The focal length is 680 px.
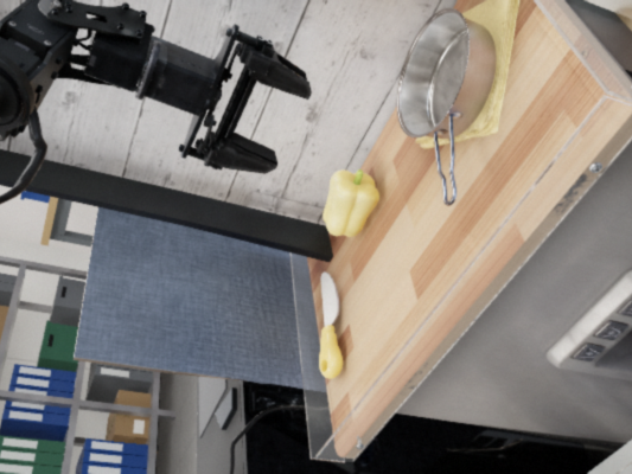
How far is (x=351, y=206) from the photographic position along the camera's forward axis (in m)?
0.63

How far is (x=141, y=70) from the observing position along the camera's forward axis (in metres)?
0.44

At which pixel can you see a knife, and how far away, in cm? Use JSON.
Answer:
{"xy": [329, 369], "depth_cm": 63.1}

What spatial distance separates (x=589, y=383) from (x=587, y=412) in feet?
0.17

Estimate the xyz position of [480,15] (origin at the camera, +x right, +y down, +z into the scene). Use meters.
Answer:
(0.126, -0.169, 0.526)

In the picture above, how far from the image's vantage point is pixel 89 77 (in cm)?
45.2

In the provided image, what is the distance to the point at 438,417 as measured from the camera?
2.035 feet

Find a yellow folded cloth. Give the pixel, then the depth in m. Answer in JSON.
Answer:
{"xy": [502, 14], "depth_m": 0.499}

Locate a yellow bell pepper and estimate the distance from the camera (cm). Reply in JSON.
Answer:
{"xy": [361, 189], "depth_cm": 63.1}

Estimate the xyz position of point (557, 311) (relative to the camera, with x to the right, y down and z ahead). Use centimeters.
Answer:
(18.5, 5.7, 52.7)

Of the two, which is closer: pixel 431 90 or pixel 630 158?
pixel 630 158

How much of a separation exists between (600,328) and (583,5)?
0.24 metres

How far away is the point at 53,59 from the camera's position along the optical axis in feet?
1.32

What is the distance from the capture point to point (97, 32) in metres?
0.43

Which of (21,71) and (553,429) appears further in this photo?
(553,429)

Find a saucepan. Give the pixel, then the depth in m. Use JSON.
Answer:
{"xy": [455, 88], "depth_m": 0.539}

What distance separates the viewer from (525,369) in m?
0.58

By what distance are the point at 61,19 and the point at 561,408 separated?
527mm

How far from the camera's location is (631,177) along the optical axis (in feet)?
1.43

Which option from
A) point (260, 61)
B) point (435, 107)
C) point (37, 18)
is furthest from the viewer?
point (435, 107)

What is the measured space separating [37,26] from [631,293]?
44.1 cm
